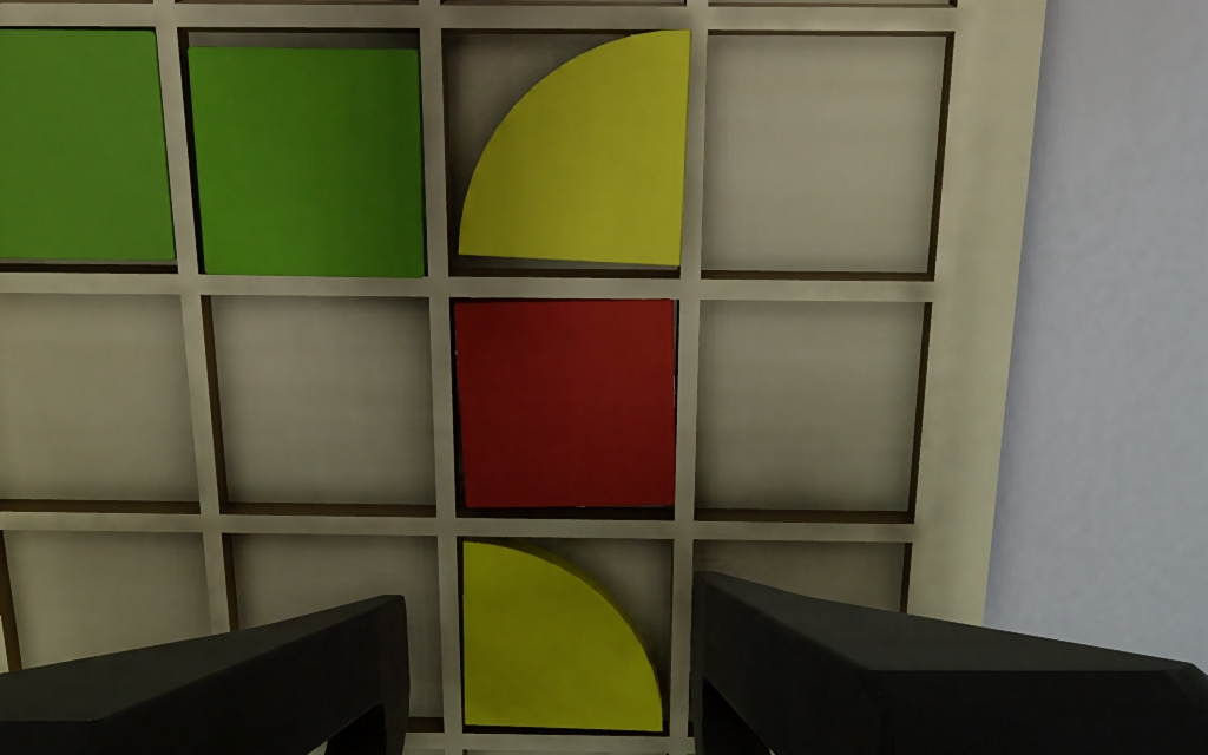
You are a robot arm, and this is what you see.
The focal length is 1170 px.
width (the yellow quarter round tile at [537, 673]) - 2.1 centimeters
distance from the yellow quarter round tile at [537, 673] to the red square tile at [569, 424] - 3.2 centimeters
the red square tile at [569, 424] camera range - 13.5 centimeters
